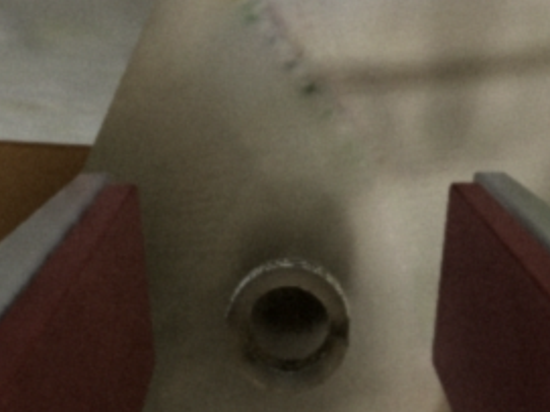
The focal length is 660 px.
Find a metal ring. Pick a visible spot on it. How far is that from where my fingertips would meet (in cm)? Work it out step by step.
Where the fingertips would meet: at (294, 277), depth ≈ 7.7 cm
Metal ring: at (236, 329), depth ≈ 9.3 cm
Ahead = object depth - fingertip depth = 9.3 - 7.7 = 1.6 cm
Right of the fingertips ≈ -0.8 cm
Down from the fingertips ≈ 0.7 cm
Distance = √(ahead² + right² + down²) = √(1.6² + (-0.8)² + 0.7²) = 1.9 cm
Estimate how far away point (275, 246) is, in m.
0.105
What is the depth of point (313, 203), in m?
0.105
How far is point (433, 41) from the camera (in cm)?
10.5
